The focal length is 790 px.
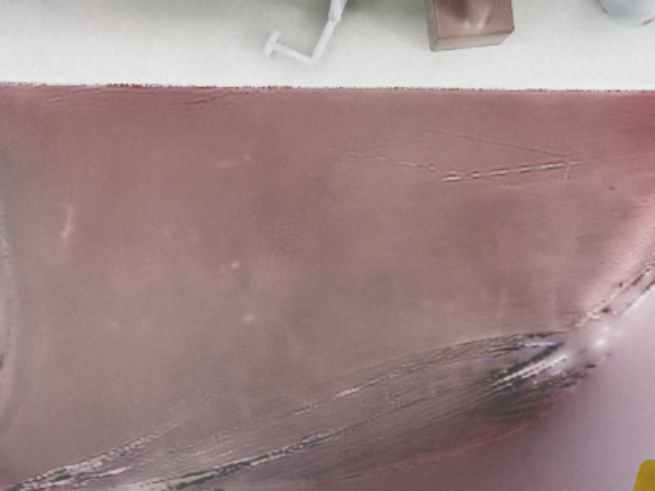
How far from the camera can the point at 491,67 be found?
40.5cm

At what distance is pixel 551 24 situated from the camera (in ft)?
1.329

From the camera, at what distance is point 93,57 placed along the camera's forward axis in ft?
1.318

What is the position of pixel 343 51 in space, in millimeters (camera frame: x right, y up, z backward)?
(8, 100, -404)

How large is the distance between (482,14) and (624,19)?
3.27 inches

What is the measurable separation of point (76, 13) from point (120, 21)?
23mm

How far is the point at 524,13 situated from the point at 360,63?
88mm

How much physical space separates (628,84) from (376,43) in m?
0.131

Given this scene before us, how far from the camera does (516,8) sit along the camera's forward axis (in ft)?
1.327

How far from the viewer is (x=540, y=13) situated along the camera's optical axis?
40.5 centimetres

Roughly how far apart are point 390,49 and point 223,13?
3.46 inches

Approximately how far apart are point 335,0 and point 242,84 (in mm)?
68

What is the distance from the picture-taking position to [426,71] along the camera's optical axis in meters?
0.404

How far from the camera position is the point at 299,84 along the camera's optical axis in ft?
1.324

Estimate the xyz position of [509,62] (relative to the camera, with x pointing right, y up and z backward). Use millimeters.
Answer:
(93, 94, -405)

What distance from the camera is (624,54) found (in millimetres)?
406

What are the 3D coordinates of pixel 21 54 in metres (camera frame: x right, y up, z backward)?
(-0.157, 0.098, -0.401)

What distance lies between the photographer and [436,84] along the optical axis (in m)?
0.404
